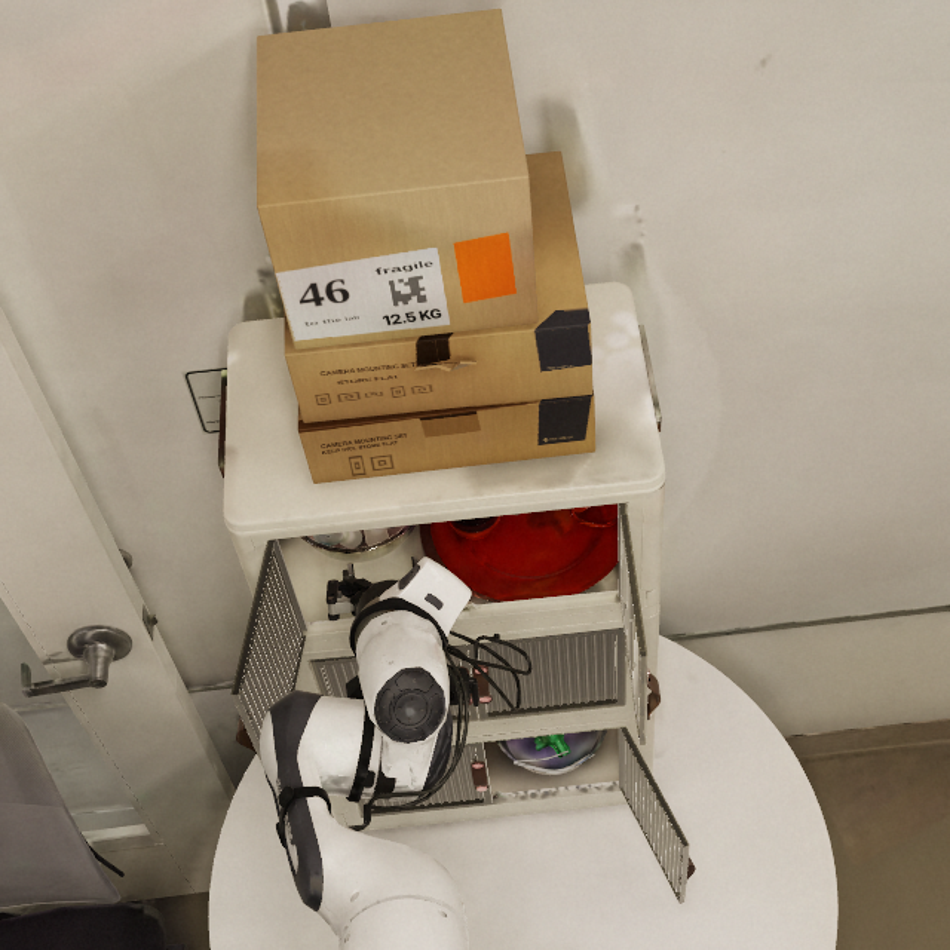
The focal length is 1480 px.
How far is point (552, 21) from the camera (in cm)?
152.4
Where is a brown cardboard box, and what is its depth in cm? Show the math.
Position in the image: (423, 431)
Endpoints: (302, 445), (595, 432)
Span in pixels = sqrt((595 - 302)^2 + (445 - 432)^2) = 293 px
Physical span: about 30.6 cm
Depth = focal length * physical span / span in pixels = 1480 * 30.6 / 293 = 154.6 cm
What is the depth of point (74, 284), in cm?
176.6
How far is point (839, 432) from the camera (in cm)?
212.6
